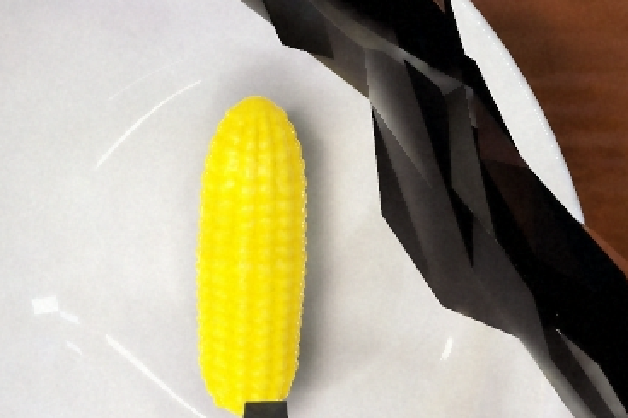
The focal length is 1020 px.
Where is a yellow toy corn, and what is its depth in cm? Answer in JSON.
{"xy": [258, 140], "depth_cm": 26.1}
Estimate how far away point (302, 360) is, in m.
0.30
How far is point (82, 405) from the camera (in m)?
0.32
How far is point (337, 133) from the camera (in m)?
0.28
